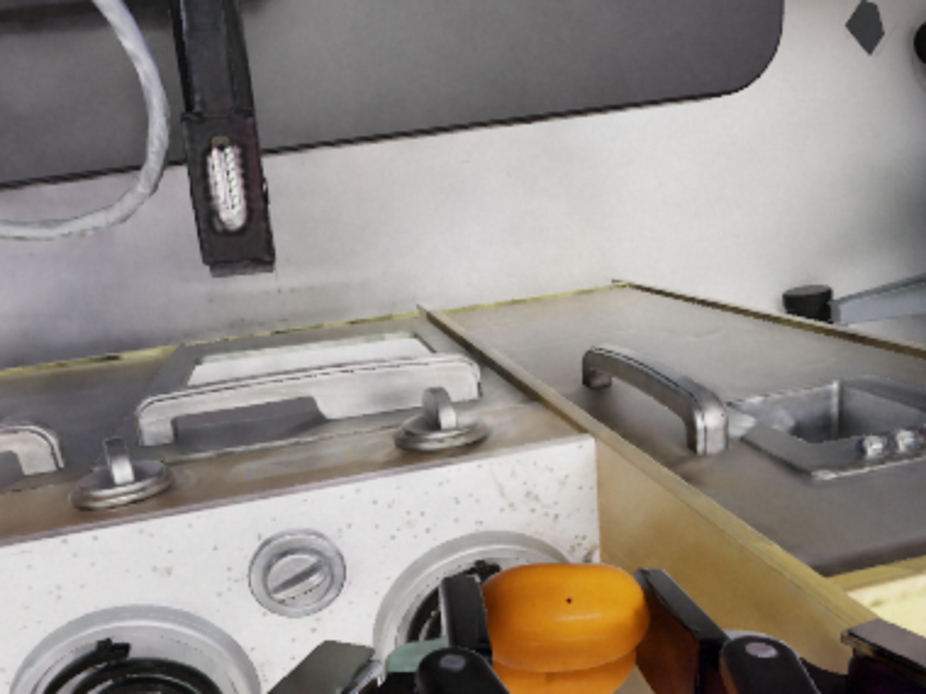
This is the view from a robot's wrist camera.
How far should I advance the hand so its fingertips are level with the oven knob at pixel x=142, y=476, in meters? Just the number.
0.255
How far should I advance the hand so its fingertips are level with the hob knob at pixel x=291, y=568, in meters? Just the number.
0.220
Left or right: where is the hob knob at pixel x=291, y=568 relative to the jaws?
left
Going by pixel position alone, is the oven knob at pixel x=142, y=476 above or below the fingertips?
above
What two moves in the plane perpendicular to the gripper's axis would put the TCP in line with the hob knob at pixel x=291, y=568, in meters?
left by 0.095, down by 0.077
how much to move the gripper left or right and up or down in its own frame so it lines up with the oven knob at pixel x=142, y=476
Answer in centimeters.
left by 18.3, down by 3.4
